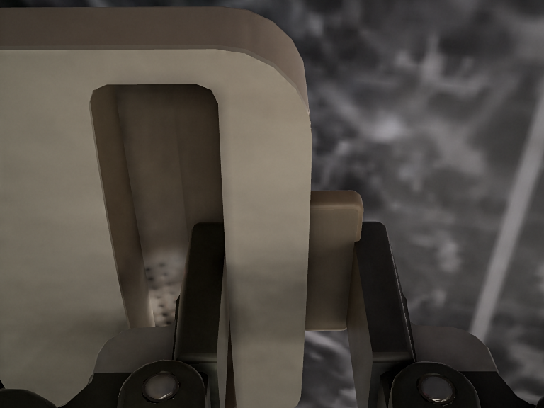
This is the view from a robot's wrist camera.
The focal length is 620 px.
(1) Between point (103, 216) and point (177, 266), which is nearer the lens?
Solution: point (103, 216)
(2) Please compute the straight-line distance between point (103, 216) and point (163, 158). Answer in cm. Round it.
Solution: 2 centimetres
(3) How far is point (190, 276) from me, looking through this camera in cm? Round it.
Solution: 11 centimetres
